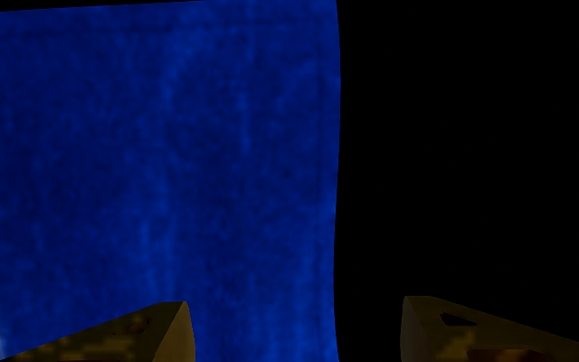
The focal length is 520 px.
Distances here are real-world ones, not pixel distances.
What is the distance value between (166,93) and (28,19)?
0.111 feet

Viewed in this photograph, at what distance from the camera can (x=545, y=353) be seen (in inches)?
2.71

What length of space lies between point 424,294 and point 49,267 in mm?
89

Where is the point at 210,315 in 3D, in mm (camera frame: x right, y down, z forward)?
(-19, 32, 125)

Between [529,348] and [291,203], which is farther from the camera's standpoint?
[291,203]

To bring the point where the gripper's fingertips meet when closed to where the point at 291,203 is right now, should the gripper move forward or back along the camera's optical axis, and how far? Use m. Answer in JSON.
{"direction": "forward", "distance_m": 0.024}

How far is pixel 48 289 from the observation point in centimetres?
12.0

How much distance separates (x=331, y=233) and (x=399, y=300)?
0.082 ft

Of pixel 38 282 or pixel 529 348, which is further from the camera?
pixel 38 282

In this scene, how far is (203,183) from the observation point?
119 mm

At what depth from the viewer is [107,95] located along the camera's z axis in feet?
0.38

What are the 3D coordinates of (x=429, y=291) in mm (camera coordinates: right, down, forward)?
(34, 27, 128)

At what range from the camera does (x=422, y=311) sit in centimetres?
8.3

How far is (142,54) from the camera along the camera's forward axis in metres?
0.12

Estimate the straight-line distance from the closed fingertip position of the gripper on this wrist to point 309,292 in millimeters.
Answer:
29

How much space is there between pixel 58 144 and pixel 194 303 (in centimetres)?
4.8

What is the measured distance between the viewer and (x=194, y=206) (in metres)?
0.12

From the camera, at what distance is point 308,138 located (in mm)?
118

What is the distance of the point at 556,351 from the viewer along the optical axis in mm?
69

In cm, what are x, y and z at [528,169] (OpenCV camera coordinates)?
(5.6, -0.3, 12.1)

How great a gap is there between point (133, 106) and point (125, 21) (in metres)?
0.02

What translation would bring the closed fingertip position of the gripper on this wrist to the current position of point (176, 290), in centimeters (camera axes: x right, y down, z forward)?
(-2.8, 0.2, 2.9)

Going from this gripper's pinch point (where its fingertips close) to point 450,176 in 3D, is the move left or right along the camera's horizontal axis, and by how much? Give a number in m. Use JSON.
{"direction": "right", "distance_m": 0.036}

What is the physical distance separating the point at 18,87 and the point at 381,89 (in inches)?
3.19
